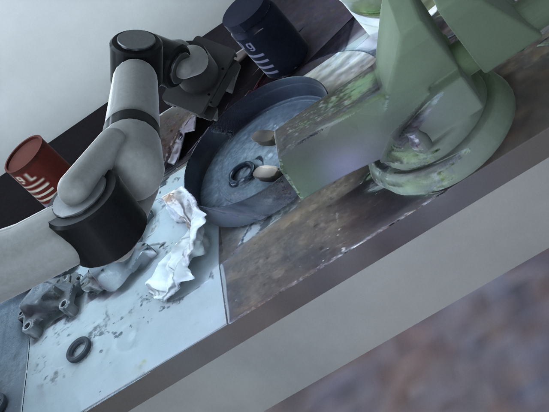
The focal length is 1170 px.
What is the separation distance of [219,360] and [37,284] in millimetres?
1543

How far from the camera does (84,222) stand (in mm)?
1153

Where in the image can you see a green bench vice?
(425, 126)

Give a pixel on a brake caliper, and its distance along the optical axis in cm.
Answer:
(63, 292), 181.7 cm

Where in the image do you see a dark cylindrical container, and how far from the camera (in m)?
[261, 37], 1.848 m

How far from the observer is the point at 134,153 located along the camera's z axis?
1.213 m

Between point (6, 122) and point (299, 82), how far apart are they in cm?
73.5

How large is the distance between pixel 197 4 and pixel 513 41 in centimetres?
87.8

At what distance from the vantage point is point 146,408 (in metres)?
2.787

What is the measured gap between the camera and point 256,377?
276.8 centimetres

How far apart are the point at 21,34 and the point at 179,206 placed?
0.614 meters

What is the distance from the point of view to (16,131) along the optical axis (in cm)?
228.6

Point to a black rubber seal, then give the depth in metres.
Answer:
(70, 354), 1.735 metres

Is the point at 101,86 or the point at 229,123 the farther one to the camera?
the point at 101,86

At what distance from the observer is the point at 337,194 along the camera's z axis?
161.0 centimetres

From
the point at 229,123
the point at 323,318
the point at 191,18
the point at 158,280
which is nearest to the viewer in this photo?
the point at 158,280

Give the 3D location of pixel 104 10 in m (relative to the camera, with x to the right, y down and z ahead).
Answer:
(-0.314, -0.361, 2.152)

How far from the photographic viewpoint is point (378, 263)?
259.8 cm

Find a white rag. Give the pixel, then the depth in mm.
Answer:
(175,201), 1755 mm

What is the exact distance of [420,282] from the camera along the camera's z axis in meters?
2.646

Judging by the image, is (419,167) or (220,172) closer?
(419,167)

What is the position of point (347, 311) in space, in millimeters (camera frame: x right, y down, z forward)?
(167, 241, 2673)
